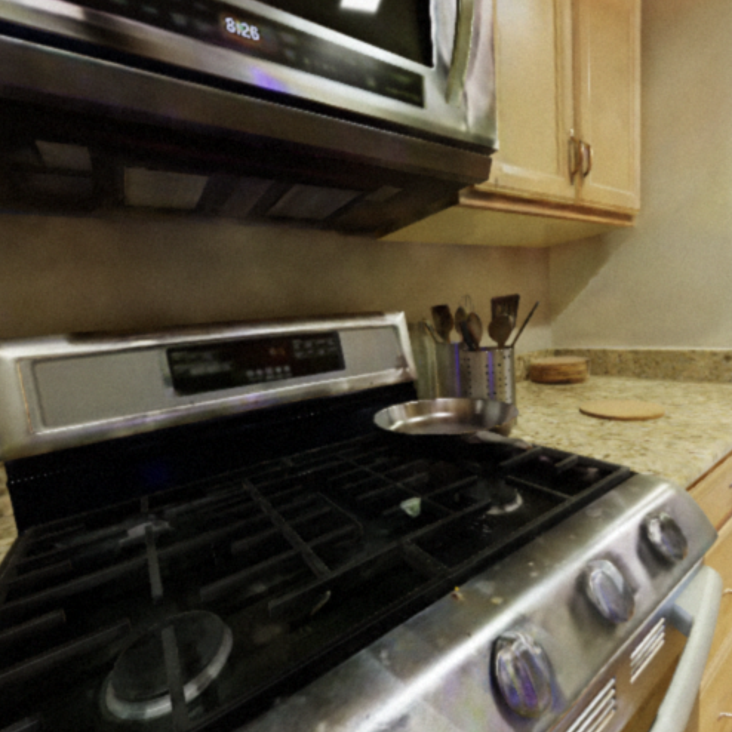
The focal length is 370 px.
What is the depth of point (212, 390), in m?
0.632
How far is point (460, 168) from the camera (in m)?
0.620
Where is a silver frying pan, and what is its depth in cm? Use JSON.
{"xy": [442, 421], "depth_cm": 82.1}
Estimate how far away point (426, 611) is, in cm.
30.6
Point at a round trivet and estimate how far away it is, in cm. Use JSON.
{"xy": [612, 406], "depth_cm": 87.4}
